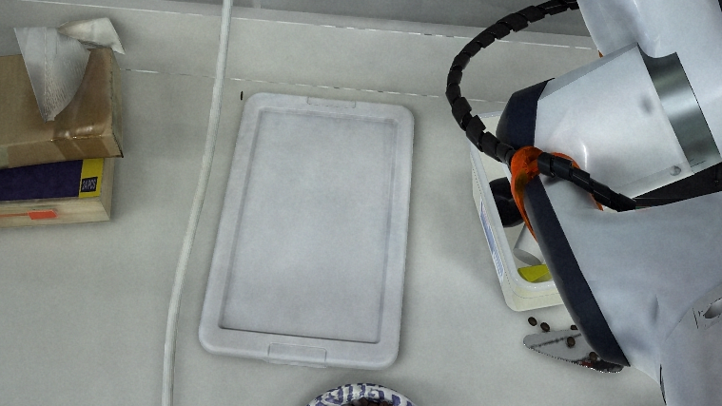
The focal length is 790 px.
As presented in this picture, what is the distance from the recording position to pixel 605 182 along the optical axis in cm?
50.9

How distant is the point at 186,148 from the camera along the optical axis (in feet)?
3.062

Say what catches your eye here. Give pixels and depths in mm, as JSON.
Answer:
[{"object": "patterned bowl", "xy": [344, 396], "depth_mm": 753}, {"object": "white cable", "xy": [193, 221], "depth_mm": 770}, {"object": "wooden box", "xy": [88, 181], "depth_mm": 851}]

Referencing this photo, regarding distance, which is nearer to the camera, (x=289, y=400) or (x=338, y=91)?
(x=289, y=400)

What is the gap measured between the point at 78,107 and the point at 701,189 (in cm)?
61.7

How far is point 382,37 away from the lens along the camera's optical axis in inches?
35.51

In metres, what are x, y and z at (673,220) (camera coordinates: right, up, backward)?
(0.136, -0.007, -0.345)

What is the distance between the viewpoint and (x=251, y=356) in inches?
31.56

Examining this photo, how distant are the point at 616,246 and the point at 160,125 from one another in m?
0.694

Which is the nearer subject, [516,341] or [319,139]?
[516,341]

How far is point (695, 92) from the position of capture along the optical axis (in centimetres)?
47.5

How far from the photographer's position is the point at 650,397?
80.2cm

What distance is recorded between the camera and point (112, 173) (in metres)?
0.902

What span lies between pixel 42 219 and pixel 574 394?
0.591 meters

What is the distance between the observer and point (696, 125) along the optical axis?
480 mm

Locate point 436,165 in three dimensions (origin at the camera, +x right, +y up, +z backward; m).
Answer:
(0.089, 0.044, -0.934)

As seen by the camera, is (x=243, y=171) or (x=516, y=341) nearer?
(x=516, y=341)

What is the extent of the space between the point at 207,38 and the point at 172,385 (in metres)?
0.412
